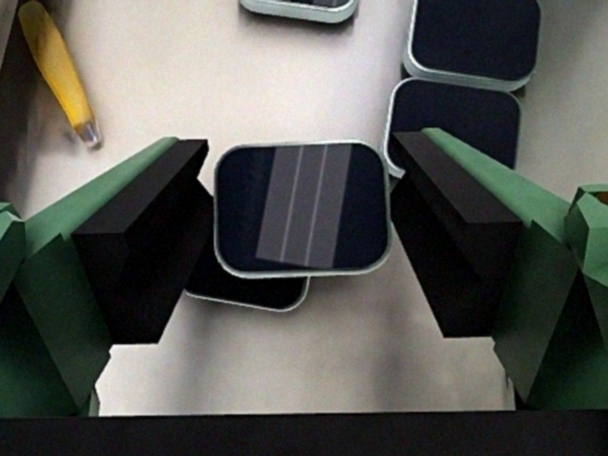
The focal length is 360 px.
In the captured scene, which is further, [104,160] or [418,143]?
[104,160]

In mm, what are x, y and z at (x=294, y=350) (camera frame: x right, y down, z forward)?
(-4, 46, 136)

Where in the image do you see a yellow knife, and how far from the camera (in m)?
(58,56), 0.143 m

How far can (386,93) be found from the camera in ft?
0.476

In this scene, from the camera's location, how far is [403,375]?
134 millimetres

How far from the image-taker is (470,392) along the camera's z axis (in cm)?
13.3

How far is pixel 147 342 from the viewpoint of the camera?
60mm

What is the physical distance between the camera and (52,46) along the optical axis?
0.144 meters

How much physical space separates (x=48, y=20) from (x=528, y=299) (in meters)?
0.188

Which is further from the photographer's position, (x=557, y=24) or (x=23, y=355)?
(x=557, y=24)

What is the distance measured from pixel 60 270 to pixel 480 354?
0.445 feet

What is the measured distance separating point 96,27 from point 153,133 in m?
0.053

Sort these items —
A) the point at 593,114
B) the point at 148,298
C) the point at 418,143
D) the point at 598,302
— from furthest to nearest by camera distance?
the point at 593,114
the point at 418,143
the point at 148,298
the point at 598,302

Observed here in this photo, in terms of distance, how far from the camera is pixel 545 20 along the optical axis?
0.146 meters

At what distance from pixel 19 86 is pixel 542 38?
0.700 feet

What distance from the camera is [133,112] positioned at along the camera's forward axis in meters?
0.147

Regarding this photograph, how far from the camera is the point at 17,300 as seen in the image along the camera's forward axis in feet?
0.136

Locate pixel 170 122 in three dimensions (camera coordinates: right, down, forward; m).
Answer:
(-0.054, -0.043, 0.146)
